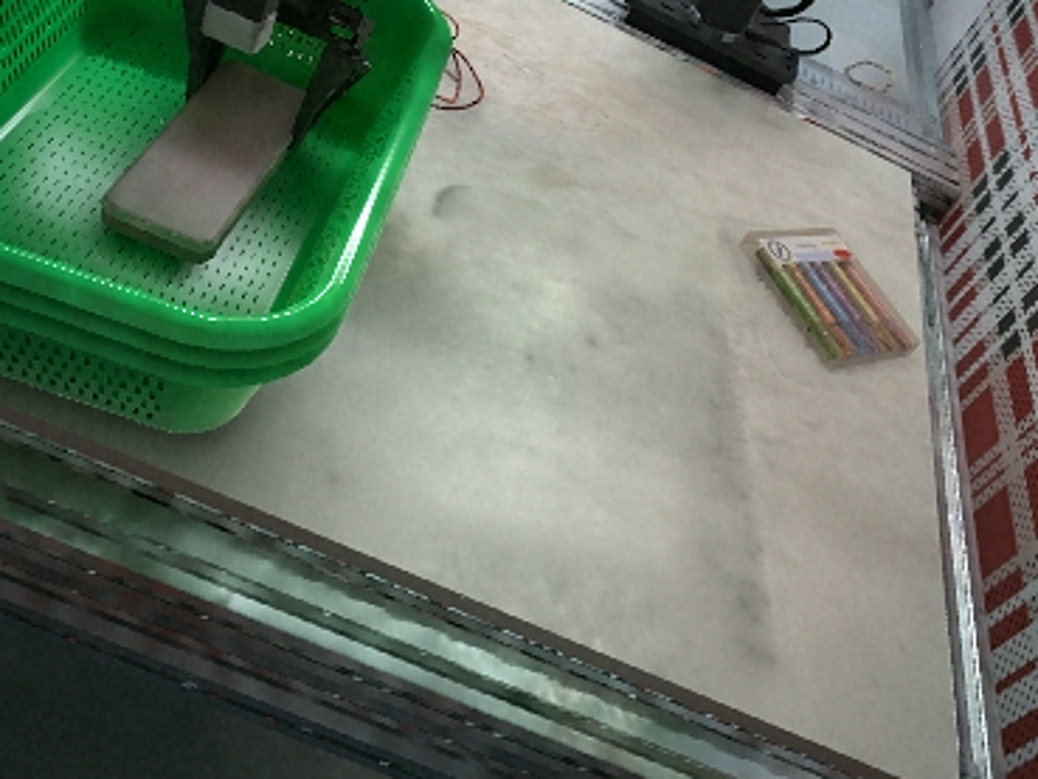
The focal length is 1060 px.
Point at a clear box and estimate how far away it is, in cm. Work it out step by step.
Position in the image: (839, 338)
Edge pixels: (780, 231), (878, 362)
Size in the image = sqrt((878 - 780)**2 + (362 - 231)**2) = 164 px
Physical size ~ 14.0 cm
Depth = focal length * physical size / size in the image = 1060 * 14.0 / 164 = 90.5 cm
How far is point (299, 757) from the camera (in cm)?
106.3
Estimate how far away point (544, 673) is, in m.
0.580
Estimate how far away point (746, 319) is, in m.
0.843
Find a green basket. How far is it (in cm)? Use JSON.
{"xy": [192, 411], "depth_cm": 54.5}
